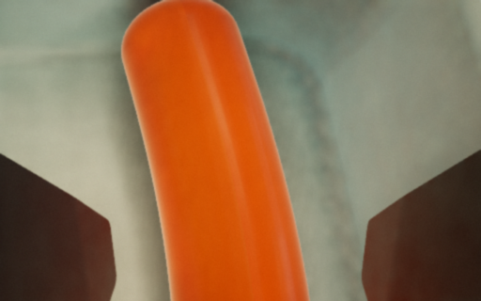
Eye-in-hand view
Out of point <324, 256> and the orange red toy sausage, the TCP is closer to the orange red toy sausage.
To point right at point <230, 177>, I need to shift 0.2 centimeters to the left and 0.4 centimeters up.
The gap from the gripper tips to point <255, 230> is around 1.1 centimeters.
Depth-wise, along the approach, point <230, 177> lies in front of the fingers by 1.6 centimeters.
